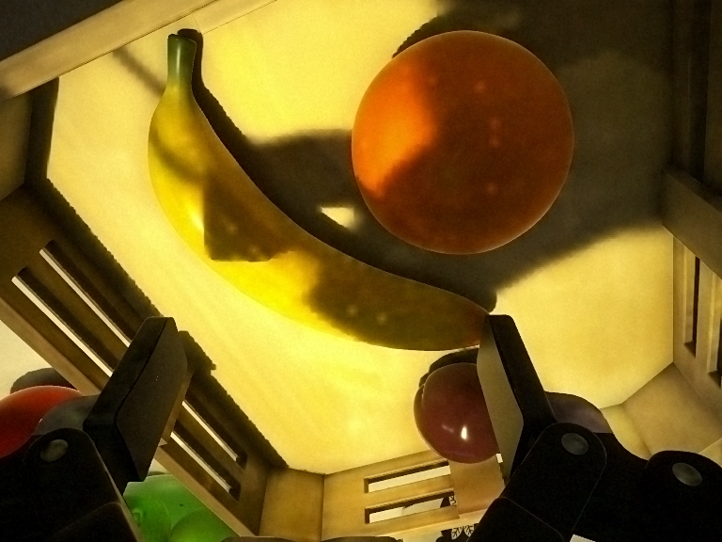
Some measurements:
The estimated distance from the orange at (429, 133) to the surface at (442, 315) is 4.1 inches.
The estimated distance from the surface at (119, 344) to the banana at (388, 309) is 5.2 inches.
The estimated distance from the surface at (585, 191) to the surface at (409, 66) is 4.6 inches.
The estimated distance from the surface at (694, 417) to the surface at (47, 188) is 13.3 inches.
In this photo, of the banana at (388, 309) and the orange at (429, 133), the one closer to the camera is the orange.
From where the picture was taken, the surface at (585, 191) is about 8.2 inches away.
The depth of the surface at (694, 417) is 9.9 inches.
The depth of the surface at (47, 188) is 8.0 inches.
